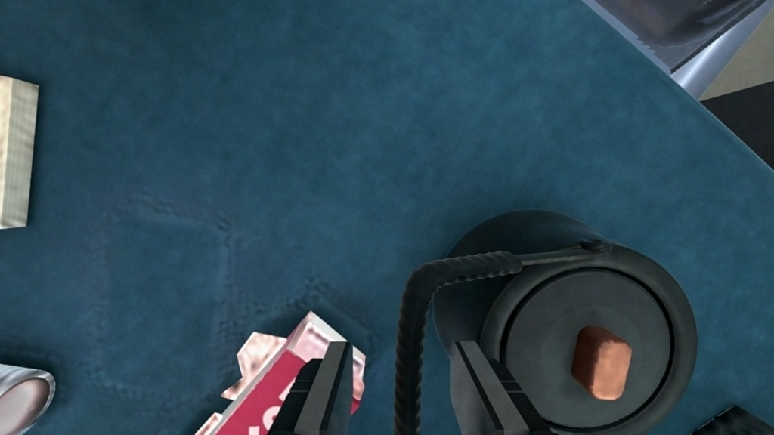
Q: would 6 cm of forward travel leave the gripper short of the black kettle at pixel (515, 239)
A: no
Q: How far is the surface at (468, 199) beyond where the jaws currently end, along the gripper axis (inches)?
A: About 3.0 in along the axis.
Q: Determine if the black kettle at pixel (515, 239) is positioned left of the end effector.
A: no
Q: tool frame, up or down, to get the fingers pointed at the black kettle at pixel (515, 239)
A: It's up in the gripper's frame.
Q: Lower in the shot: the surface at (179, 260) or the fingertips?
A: The fingertips are lower in the shot.
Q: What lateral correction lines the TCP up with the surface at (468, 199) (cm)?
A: 4.0 cm right.
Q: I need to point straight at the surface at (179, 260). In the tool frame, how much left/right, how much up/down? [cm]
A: It's 12.1 cm left and 1.8 cm up in the gripper's frame.
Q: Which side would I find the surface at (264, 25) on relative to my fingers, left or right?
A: Easy: left.
